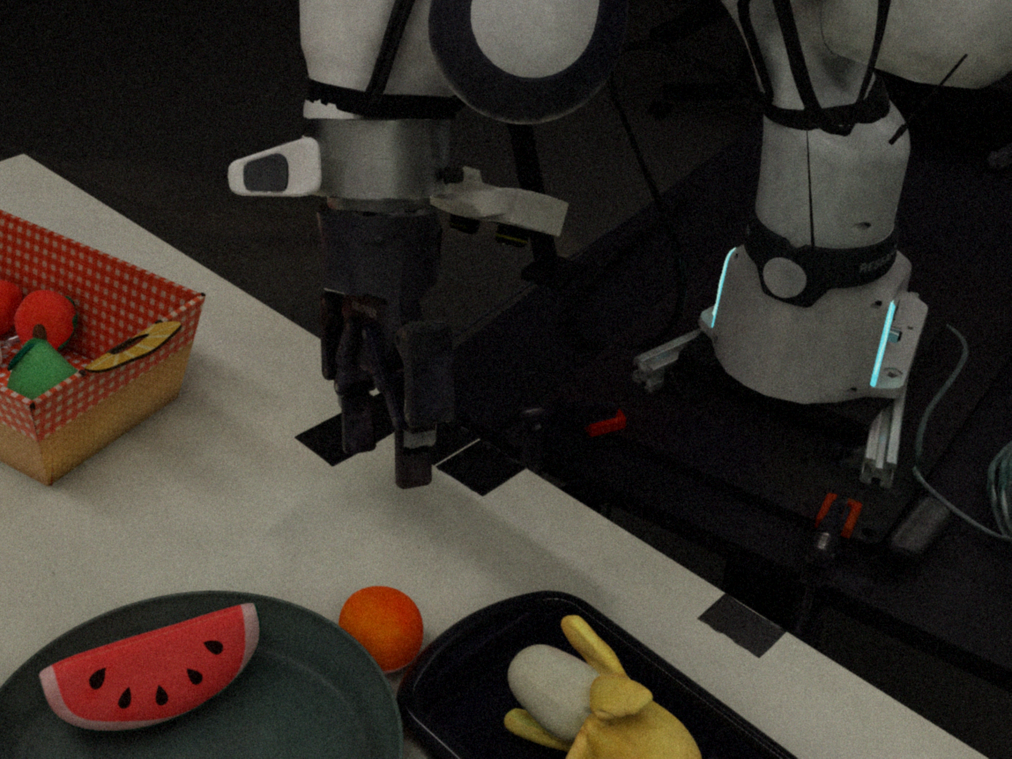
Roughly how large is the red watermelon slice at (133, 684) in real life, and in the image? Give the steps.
Physical span ~ 12.5 cm
Edges: (51, 709), (258, 646)
Apparent span = sqrt((258 - 51)**2 + (709 - 646)**2) = 216 px
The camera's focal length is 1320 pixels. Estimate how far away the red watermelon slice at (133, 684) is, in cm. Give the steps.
Distance from the camera = focal length * physical span / apparent span = 1320 * 12.5 / 216 = 76.4 cm
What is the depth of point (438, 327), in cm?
75.6
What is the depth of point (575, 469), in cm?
109.8
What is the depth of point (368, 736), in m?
0.795
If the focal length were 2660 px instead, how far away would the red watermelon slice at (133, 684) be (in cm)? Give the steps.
Distance from the camera = focal length * physical span / apparent span = 2660 * 12.5 / 216 = 153.9 cm
